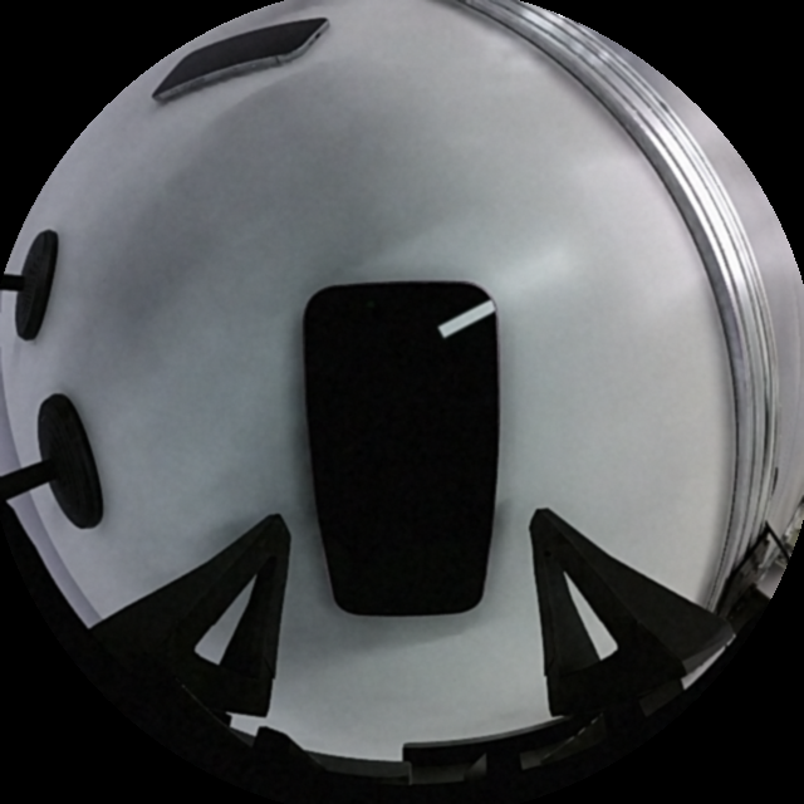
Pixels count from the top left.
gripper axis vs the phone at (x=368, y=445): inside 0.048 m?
yep

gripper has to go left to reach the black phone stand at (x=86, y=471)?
yep

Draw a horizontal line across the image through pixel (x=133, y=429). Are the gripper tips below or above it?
below

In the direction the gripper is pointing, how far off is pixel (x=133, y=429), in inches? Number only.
1.1

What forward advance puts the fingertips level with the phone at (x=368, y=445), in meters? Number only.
0.020

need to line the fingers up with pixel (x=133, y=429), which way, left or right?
left

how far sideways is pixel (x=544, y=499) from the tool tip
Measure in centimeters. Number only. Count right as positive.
6.2

